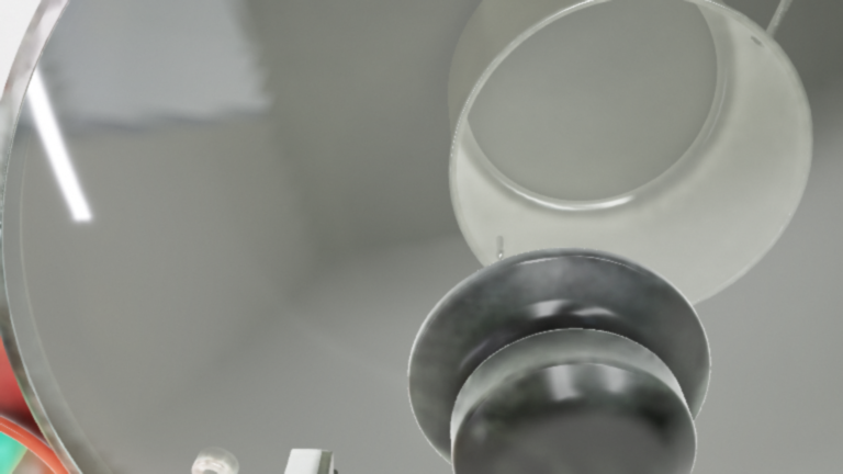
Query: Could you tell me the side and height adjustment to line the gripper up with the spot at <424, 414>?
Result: 2.6 cm left, 0.1 cm up
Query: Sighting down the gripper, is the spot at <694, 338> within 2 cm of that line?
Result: no
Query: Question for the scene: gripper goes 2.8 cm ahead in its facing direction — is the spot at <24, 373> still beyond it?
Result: yes
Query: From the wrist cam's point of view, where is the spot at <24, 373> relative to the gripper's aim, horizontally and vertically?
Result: 11.7 cm left, 0.3 cm up
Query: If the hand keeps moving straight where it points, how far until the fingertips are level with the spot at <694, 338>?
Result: about 2.1 cm
